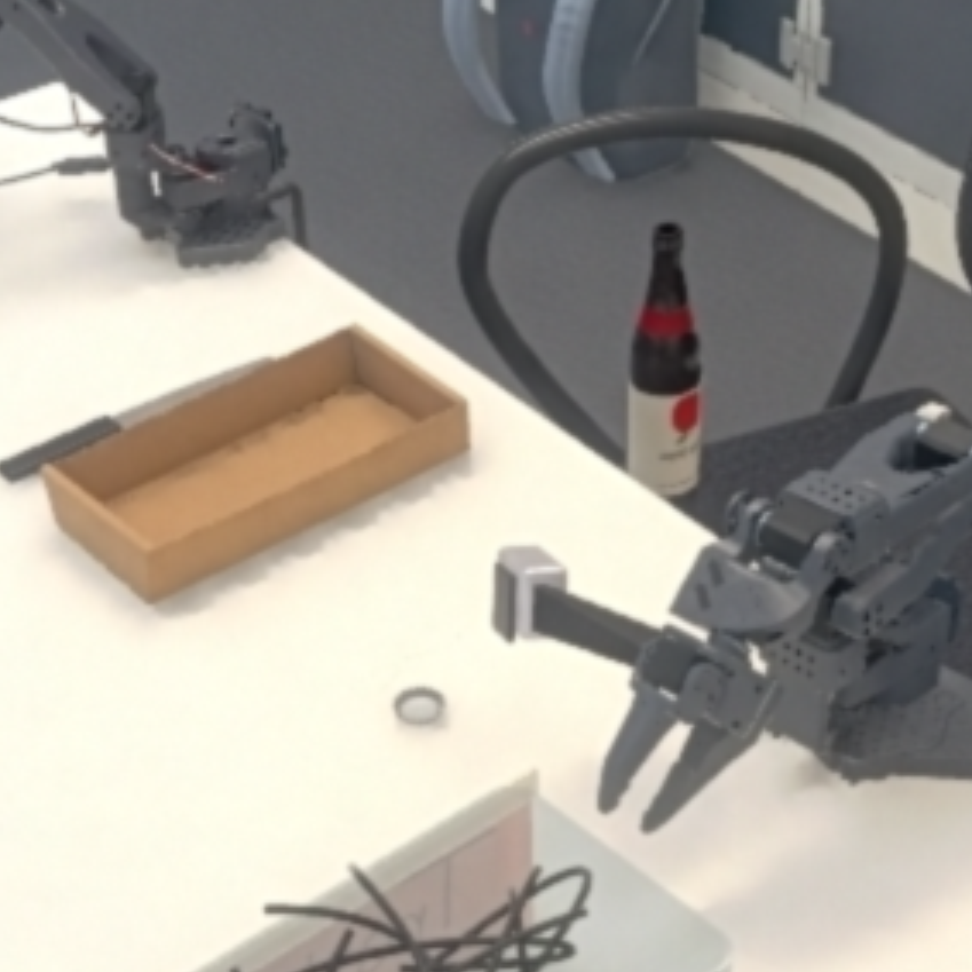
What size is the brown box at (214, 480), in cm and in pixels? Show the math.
Physical size ≈ 26.2 cm
Edges: (79, 544), (435, 377)
Size in pixels = √((435 - 79)² + (544 - 377)²) = 393 px
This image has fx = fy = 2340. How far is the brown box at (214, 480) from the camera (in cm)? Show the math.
Depth = focal length · physical size / size in pixels = 2340 · 26.2 / 393 = 156.0 cm
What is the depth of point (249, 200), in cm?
176.7
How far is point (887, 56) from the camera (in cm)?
308.2
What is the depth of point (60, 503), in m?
1.478
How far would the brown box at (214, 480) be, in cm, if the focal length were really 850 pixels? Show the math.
Depth = focal length · physical size / size in pixels = 850 · 26.2 / 393 = 56.7 cm
